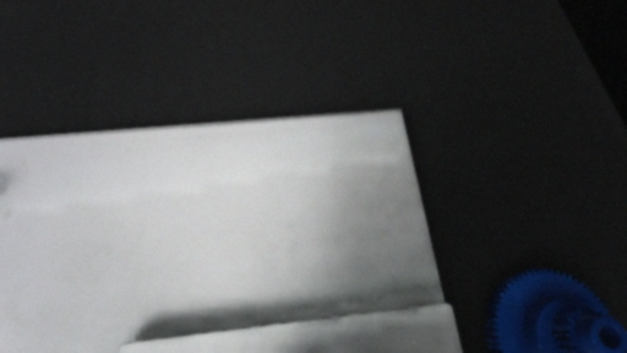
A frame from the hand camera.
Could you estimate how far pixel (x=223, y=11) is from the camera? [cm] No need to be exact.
I'd say 25 centimeters.
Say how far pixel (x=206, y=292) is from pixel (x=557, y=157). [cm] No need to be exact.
Estimated: 22 centimeters.
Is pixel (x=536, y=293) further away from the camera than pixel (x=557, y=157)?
no
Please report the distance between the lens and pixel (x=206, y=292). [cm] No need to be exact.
Close to 18 centimeters.
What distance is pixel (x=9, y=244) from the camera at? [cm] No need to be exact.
Roughly 18 centimeters.
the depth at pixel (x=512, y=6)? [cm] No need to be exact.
27 centimeters, roughly.
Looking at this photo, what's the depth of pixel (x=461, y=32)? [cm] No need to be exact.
Pixel (x=461, y=32) sits about 26 centimeters away.
